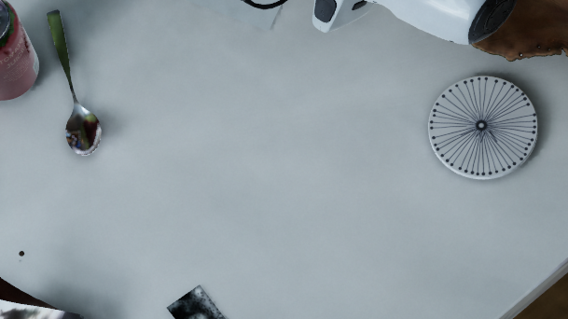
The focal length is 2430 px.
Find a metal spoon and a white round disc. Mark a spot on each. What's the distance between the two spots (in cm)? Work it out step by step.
Metal spoon: pixel (90, 135), depth ≈ 228.9 cm
White round disc: pixel (480, 117), depth ≈ 226.7 cm
Difference across the image ≈ 36.8 cm
Depth difference = 228.9 - 226.7 = 2.2 cm
Straight-line distance = sqrt(difference across the image^2 + depth difference^2) = sqrt(36.8^2 + 2.2^2) = 36.9 cm
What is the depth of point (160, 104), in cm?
230.1
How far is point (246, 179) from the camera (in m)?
2.267
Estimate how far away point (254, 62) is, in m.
2.311
